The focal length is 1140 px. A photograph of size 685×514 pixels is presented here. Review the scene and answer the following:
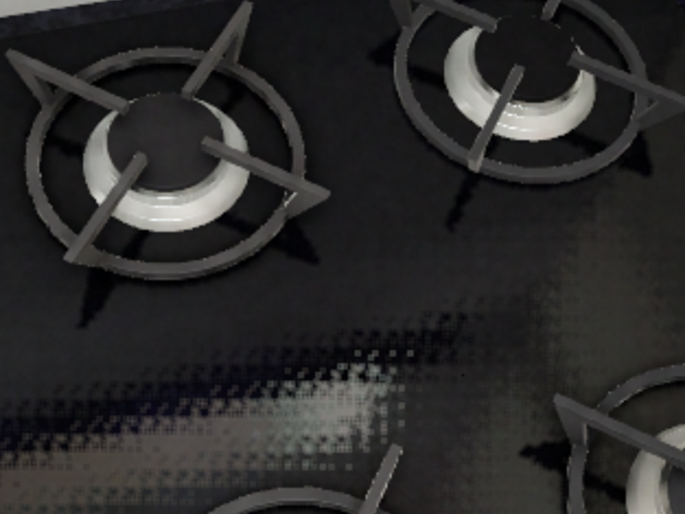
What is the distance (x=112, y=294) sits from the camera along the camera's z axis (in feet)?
2.000

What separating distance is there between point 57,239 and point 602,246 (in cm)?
30.6

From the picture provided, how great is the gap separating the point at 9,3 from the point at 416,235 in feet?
0.949

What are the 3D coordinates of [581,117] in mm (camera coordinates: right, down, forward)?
(145, -85, 698)

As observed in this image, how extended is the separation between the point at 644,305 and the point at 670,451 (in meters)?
0.108

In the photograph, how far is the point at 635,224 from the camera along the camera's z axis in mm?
665

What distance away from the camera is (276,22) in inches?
28.22

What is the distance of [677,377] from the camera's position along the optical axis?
0.610 metres

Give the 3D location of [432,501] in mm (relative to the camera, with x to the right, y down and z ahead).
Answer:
(45, 123, 568)

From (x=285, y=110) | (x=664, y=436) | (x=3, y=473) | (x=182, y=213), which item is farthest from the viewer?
(x=285, y=110)

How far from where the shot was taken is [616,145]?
2.246 ft

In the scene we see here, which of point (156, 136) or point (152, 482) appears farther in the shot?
point (156, 136)

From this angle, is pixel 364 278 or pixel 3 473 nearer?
pixel 3 473

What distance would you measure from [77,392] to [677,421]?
0.314 m

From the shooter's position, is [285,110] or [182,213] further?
[285,110]

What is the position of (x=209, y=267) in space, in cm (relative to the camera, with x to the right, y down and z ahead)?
(-7.2, 0.6, 61.6)

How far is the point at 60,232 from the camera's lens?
61.7cm

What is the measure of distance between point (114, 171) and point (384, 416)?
0.201 meters

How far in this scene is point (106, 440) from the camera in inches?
22.35

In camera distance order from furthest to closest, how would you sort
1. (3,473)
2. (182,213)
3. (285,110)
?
(285,110) → (182,213) → (3,473)

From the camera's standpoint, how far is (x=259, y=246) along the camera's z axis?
62.8cm

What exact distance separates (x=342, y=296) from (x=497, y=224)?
0.103m

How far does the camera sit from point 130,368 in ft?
1.932
